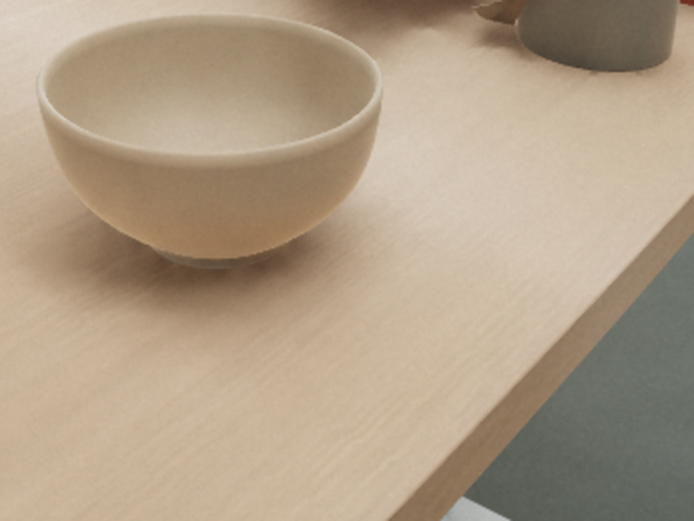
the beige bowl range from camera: 344 millimeters
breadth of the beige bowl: 89 millimeters
